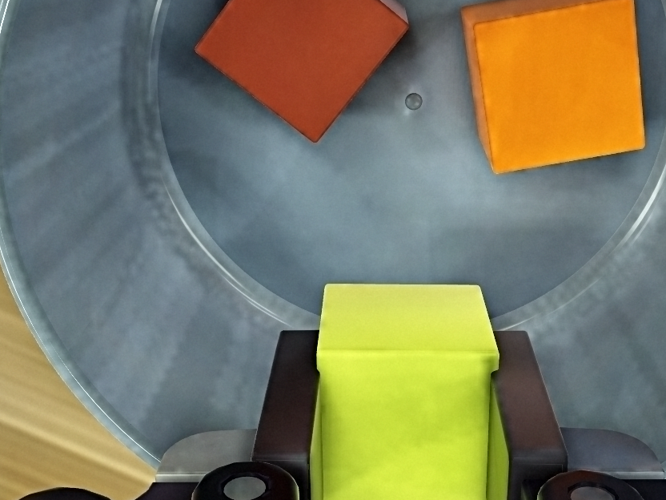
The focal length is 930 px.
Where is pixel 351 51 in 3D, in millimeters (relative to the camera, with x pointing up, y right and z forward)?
(33, 3, 154)

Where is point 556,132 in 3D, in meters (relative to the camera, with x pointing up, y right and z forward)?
(0.020, 0.038, 0.157)

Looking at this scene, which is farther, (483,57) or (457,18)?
(457,18)

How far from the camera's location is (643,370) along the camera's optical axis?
0.537 ft

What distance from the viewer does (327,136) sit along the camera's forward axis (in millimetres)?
186

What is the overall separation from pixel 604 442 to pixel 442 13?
0.302 feet

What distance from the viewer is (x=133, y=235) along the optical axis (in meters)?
0.176

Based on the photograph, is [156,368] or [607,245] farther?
[607,245]

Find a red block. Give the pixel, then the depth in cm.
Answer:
[262,43], 15.4 cm

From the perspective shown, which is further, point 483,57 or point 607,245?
point 607,245

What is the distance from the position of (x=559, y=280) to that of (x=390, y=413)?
0.242ft

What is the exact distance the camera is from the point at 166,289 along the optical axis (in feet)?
0.588

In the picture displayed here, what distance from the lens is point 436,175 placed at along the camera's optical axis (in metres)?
0.188

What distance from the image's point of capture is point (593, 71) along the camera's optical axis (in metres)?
0.153

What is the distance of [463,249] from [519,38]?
5.4cm

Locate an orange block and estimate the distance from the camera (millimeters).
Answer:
[523,63], 153 millimeters

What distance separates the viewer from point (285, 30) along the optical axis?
0.153 meters

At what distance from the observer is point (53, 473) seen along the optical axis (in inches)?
8.69

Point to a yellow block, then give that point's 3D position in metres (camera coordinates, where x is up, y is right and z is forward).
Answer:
(424, 359), at (-0.015, 0.013, 0.131)

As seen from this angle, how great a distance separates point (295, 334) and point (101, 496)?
0.155 ft
